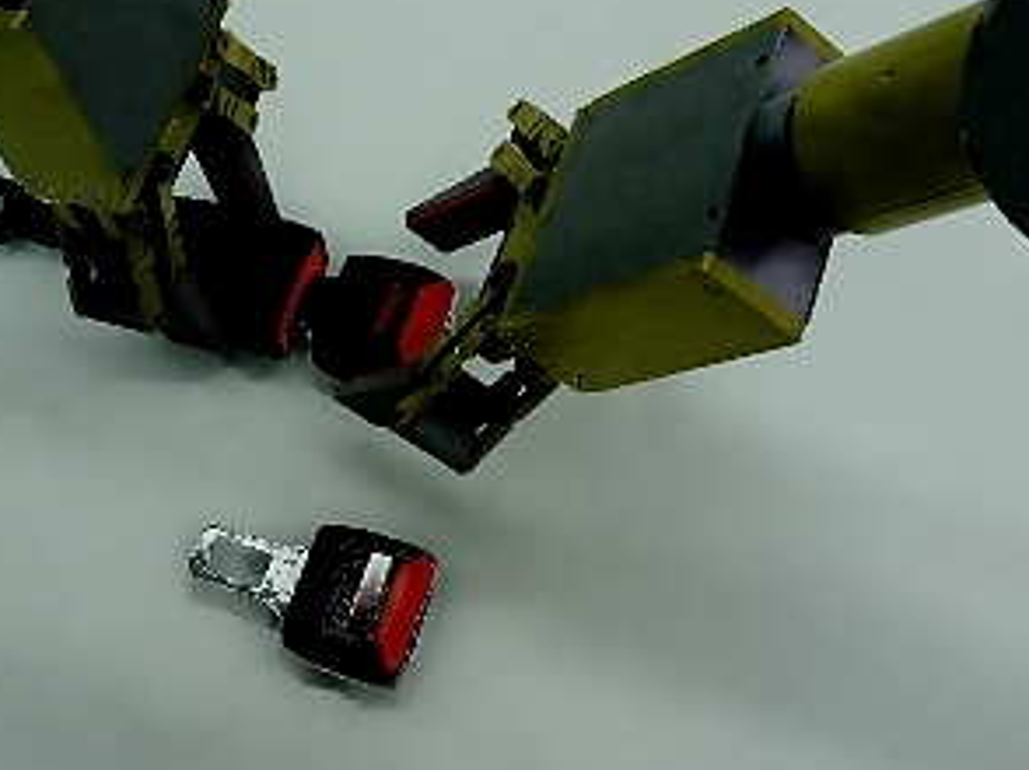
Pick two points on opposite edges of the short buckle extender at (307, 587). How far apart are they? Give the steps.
Actual size ≈ 9.1 cm
Opposite edges: (192, 549), (423, 626)
Size in pixels = sqrt((423 - 192)^2 + (626 - 549)^2) = 243 px
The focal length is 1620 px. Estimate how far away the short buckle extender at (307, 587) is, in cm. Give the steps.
Depth = focal length * actual size / size in pixels = 1620 * 9.1 / 243 = 60.7 cm
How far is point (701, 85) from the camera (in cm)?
48.0
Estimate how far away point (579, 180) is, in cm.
51.4
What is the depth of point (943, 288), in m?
0.653
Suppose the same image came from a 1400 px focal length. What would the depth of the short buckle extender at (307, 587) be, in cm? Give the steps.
Depth = focal length * actual size / size in pixels = 1400 * 9.1 / 243 = 52.4 cm
